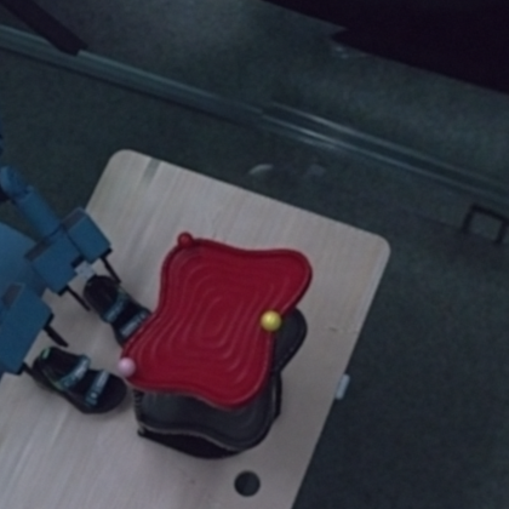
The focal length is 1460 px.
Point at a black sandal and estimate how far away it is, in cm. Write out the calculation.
Location: (90, 392)
Edges: (37, 355), (118, 405)
Apparent span = √((118 - 37)² + (405 - 355)²) = 95 px
True span ≈ 17.5 cm
Depth = focal length × true span / apparent span = 1460 × 17.5 / 95 = 268.9 cm
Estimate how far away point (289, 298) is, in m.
2.329
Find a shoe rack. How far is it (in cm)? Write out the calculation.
Location: (211, 306)
Edges: (144, 321), (284, 367)
Apparent span = √((284 - 144)² + (367 - 321)²) = 147 px
True span ≈ 26.1 cm
Depth = focal length × true span / apparent span = 1460 × 26.1 / 147 = 259.2 cm
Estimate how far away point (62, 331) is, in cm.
280.2
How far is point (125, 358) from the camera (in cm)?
243.4
